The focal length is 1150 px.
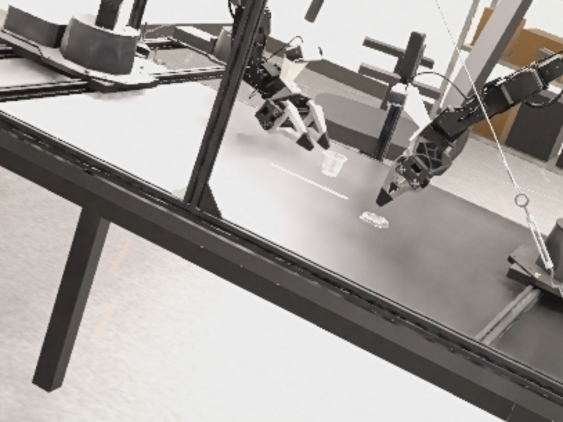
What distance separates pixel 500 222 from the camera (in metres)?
2.091

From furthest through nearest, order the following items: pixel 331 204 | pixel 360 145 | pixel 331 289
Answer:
pixel 360 145
pixel 331 204
pixel 331 289

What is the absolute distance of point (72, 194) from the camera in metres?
1.676

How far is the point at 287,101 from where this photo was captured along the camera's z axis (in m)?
2.000

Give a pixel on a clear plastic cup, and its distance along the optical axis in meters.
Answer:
(334,165), 1.993 meters

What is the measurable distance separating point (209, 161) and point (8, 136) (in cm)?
32.5

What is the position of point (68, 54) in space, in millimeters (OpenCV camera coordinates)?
(-375, -275, 2021)

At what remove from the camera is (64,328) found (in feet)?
8.031

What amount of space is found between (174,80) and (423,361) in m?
0.974

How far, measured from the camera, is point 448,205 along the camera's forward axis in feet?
6.832

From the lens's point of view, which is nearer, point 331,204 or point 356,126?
point 331,204

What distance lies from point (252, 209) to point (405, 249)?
248 mm

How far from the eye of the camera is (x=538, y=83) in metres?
1.688

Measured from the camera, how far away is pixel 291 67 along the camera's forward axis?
2.014 meters

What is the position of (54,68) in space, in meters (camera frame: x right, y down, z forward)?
(-0.396, -0.249, 2.003)

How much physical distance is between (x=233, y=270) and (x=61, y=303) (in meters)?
0.953

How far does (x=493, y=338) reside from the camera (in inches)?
57.17
